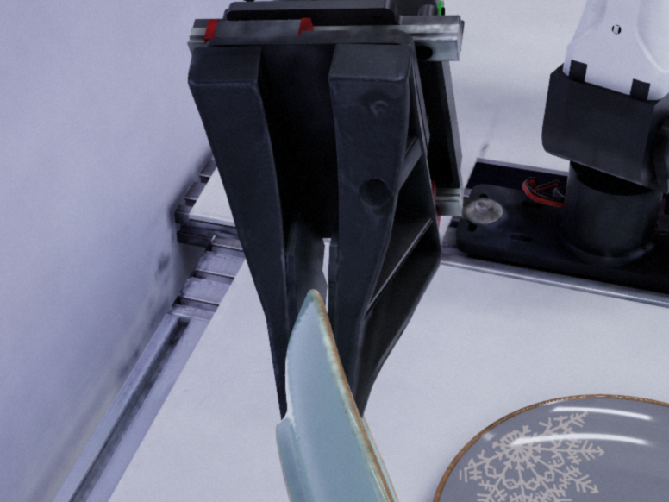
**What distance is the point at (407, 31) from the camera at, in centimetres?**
36.2cm

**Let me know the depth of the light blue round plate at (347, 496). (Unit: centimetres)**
27.3cm

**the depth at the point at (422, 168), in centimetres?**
38.9cm

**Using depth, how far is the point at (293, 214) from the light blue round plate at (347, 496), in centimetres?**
13.6cm

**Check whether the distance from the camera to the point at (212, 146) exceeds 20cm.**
Yes

